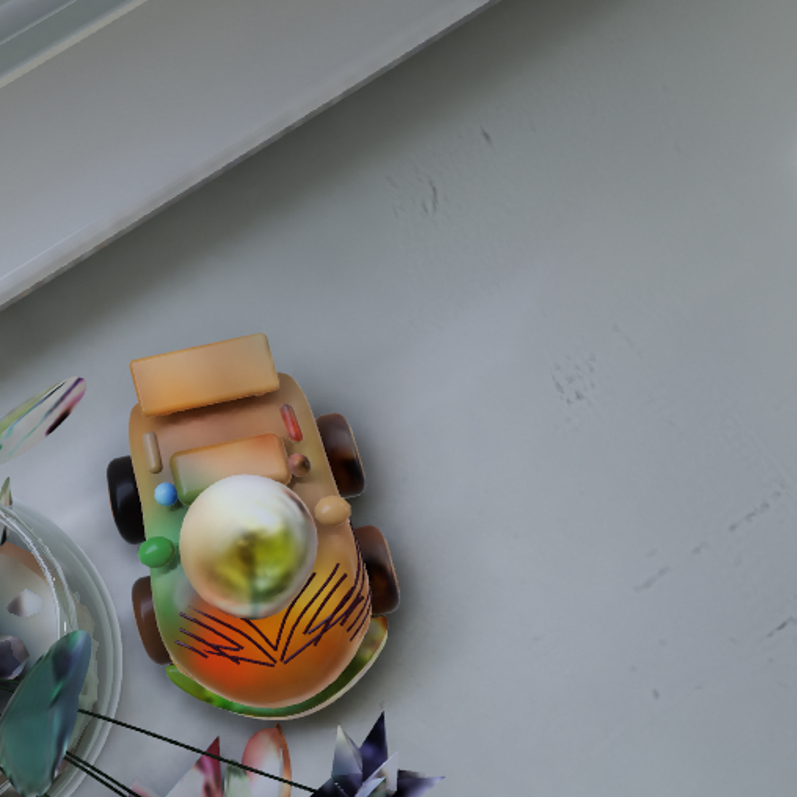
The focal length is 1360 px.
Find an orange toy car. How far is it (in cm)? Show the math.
Position in the image: (242, 612)
Edges: (209, 343), (292, 718)
Span in pixels = √((292 - 209)² + (718 - 343)²) = 384 px
Physical span ≈ 12.7 cm
Depth = focal length × physical span / span in pixels = 1360 × 12.7 / 384 = 45.0 cm
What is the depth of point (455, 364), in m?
0.51
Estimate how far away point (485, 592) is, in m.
0.48
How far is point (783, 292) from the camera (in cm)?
51.5
